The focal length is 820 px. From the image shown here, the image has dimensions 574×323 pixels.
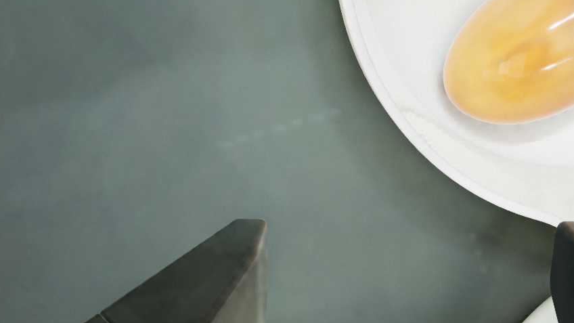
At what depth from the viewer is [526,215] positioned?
0.545 ft

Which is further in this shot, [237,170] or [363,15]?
[237,170]

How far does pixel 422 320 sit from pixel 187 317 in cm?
13.7

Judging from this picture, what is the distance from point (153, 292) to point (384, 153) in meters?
0.119

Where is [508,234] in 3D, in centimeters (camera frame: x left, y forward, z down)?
(-5.4, 20.1, 1.8)

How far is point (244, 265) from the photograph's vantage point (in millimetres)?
90

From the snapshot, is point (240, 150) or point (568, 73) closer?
point (568, 73)

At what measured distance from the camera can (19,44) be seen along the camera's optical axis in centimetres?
18.1

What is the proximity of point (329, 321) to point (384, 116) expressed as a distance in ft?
0.171

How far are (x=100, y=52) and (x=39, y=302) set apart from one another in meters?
0.060

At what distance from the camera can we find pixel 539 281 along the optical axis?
20.4 centimetres

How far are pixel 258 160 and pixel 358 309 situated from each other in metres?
0.045

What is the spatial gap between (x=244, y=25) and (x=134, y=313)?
11.7 cm

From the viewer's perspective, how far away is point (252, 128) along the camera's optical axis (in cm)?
19.0

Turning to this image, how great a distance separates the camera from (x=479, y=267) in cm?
20.2

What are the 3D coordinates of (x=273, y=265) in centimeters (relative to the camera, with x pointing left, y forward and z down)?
(0.3, 19.7, 2.5)

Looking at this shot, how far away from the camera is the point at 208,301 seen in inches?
3.14

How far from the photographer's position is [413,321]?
20.3 cm

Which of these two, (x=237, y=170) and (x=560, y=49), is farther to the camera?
(x=237, y=170)

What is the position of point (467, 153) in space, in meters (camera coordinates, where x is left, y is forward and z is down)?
(-0.039, 0.176, -0.002)

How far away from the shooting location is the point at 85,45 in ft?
0.599
